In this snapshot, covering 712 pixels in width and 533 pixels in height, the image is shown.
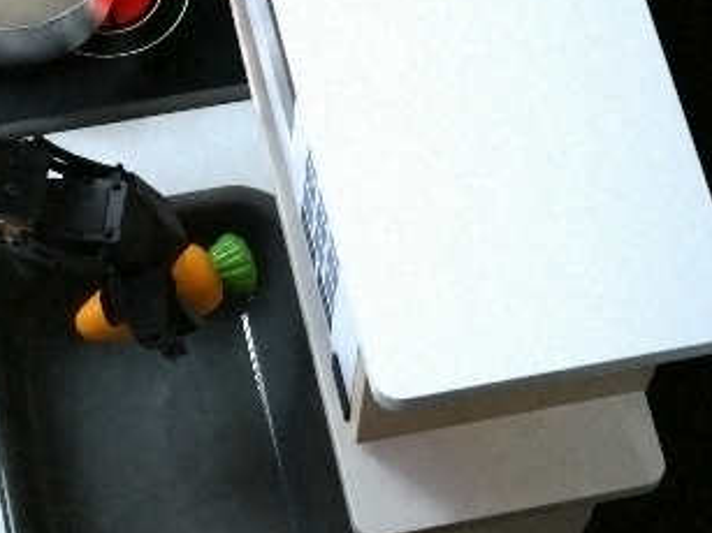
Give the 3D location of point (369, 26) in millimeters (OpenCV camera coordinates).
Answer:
(5, -82, 797)

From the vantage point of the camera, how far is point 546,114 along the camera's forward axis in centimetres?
78.5

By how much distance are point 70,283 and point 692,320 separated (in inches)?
21.60

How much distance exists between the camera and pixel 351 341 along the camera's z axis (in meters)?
0.838

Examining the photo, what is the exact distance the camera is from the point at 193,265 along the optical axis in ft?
3.741

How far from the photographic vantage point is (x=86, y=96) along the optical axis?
1241mm

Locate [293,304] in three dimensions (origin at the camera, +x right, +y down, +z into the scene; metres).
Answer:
(-0.033, 0.020, 1.206)

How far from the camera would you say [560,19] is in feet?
2.636

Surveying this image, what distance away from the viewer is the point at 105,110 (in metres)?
1.237

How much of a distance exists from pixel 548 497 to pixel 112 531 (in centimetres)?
38.5

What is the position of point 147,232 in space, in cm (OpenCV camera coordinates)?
(-9.3, -1.5, 103.7)

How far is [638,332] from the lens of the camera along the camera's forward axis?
749 millimetres

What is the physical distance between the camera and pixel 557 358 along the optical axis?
0.743 metres

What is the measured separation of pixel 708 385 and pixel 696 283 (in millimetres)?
1055

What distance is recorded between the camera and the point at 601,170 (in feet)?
2.548
